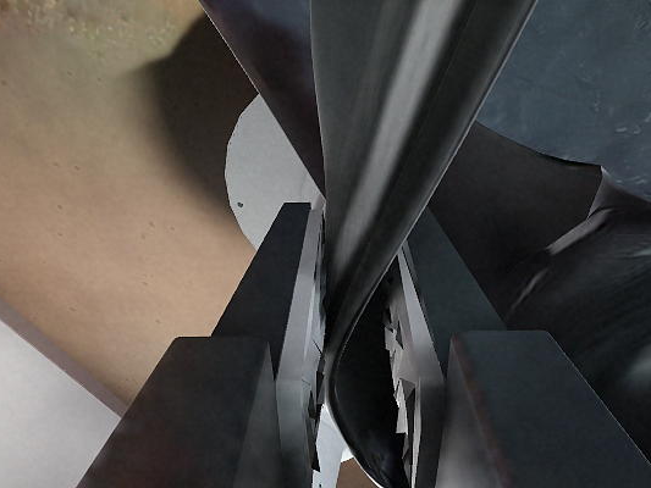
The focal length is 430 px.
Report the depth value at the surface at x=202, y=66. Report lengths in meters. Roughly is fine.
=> 1.09 m
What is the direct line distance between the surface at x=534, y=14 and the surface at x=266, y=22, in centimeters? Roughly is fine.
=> 15 cm
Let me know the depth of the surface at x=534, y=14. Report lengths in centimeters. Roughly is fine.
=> 23 cm
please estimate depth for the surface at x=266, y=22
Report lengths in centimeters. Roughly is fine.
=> 26 cm
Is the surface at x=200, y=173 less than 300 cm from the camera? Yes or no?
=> yes
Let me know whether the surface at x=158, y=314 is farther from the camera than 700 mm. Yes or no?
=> yes
